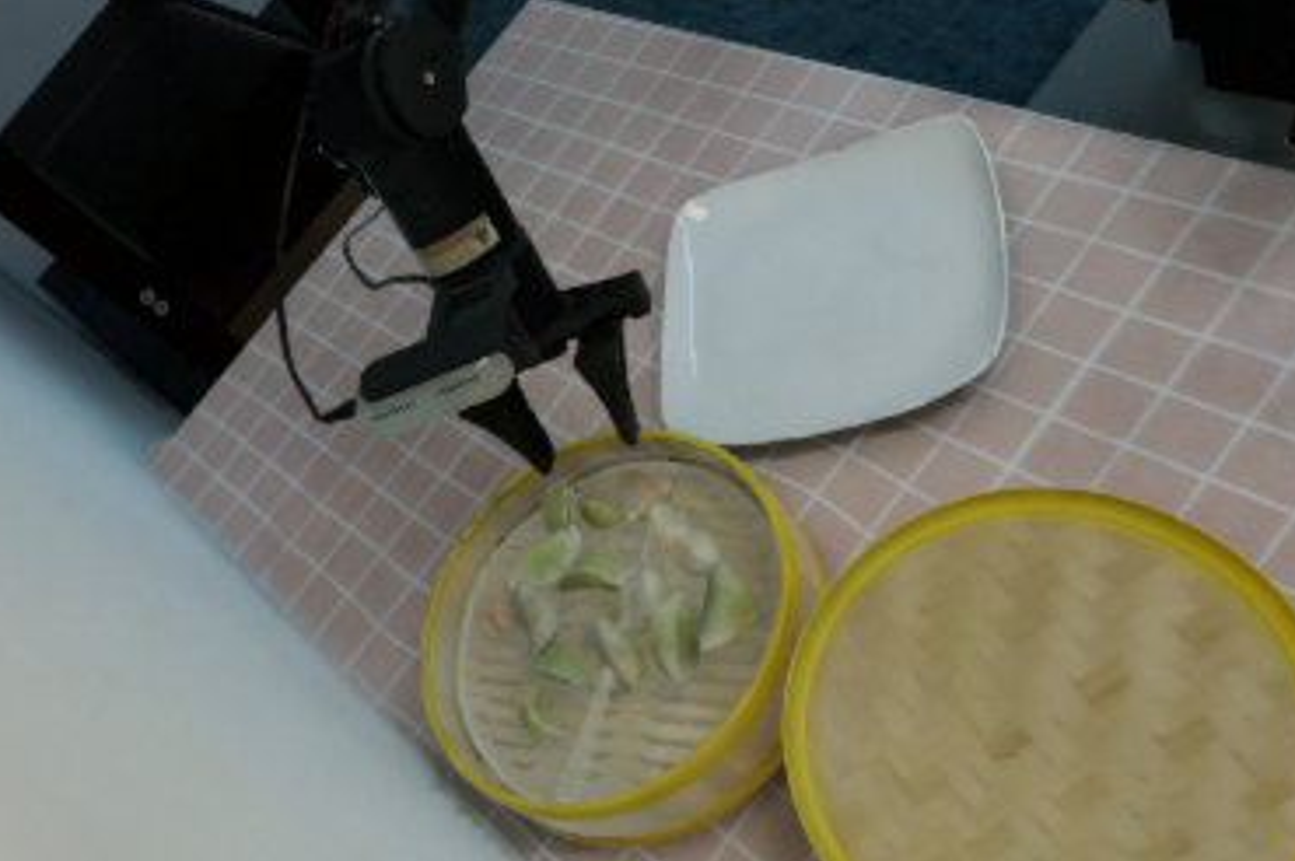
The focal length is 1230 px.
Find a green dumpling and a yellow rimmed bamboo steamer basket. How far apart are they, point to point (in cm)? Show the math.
Green dumpling: at (680, 624), depth ≈ 73.7 cm
Yellow rimmed bamboo steamer basket: at (656, 806), depth ≈ 69.4 cm
Difference in the image plane ≈ 10.1 cm
Depth difference = 73.7 - 69.4 = 4.3 cm
Total distance = √(difference in the image plane² + depth difference²) = √(10.1² + 4.3²) = 11.0 cm
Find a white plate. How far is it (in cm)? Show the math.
Location: (845, 334)
Opposite edges: (661, 347), (1003, 237)
Apparent span = √((1003 - 661)² + (347 - 237)²) = 359 px
True span ≈ 23.8 cm
Distance from the camera = focal length × true span / apparent span = 1230 × 23.8 / 359 = 81.5 cm
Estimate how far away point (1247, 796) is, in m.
0.58
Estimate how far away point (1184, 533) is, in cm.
61.4
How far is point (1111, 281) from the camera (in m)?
0.75
